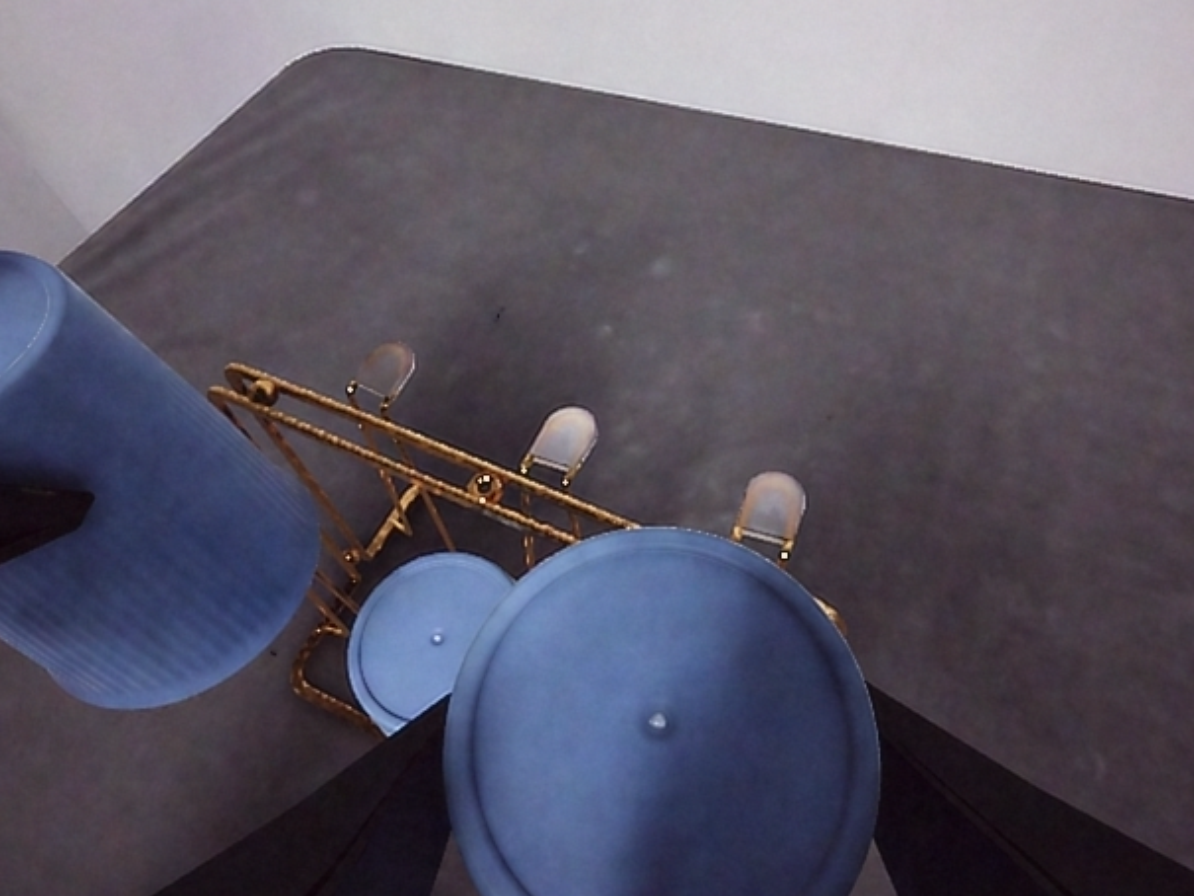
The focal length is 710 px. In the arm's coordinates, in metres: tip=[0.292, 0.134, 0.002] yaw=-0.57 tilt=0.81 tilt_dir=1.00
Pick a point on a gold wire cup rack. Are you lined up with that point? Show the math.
Gold wire cup rack: at (389, 377)
Where the gripper would land if it went straight down: (655, 792)
Error right in the picture ≈ -0.100 m
Error up in the picture ≈ 0.151 m
Picture right, in the arm's axes = (cos(yaw), sin(yaw)) = (cos(-0.57), sin(-0.57)) = (0.842, -0.540)
Picture up, in the arm's axes = (-sin(yaw), cos(yaw)) = (0.540, 0.842)
Move = error right · picture right + error up · picture up = -0.100 · (0.842, -0.540) + 0.151 · (0.540, 0.842) = (-0.003, 0.181) m
Target = tip + move = (0.292, 0.134) + (-0.003, 0.181) = (0.289, 0.315) m
Length of the move = √((-0.003)² + 0.181²) = 0.181 m
Lined up (within 0.02 m)? 0.181 ≥ 0.02, so no
